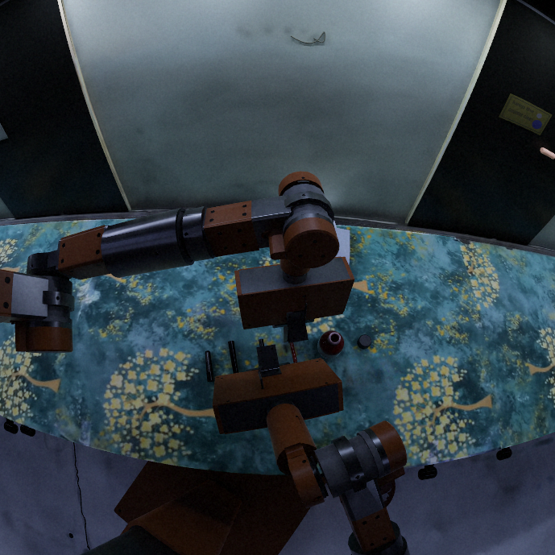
[request] What depth does the camera see the spot at pixel [368, 177] at (inches)? Just the number.
[reply] 24.0
[request] Checking: how far is the red ink bottle at [332, 337] from my camera right now (inches)? Just the number.
[reply] 20.2
[request] what is distance of the spot at pixel [457, 150] to the camera
In inches, please. Just the number.
[reply] 20.0
[request] quick q: the spot at pixel [2, 202] under 50 inches from the cam?
[reply] Yep
